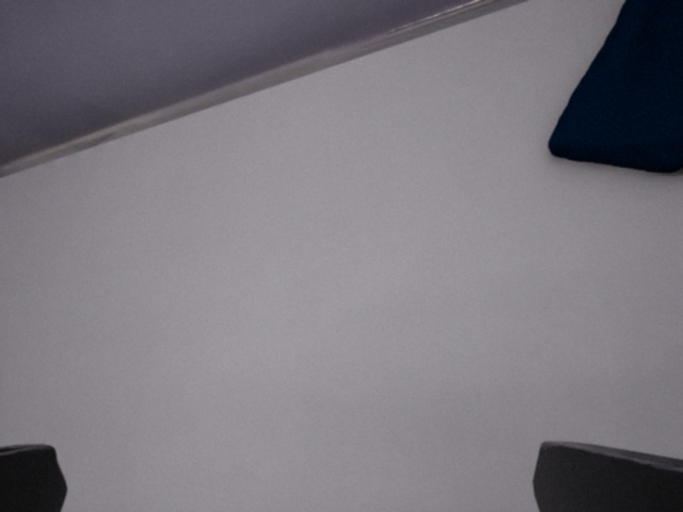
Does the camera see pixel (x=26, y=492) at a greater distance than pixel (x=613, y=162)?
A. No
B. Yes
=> A
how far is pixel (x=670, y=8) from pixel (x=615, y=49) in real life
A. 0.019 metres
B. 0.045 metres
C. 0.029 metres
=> B
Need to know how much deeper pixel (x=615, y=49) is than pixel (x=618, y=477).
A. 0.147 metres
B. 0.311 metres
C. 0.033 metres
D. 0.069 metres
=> B
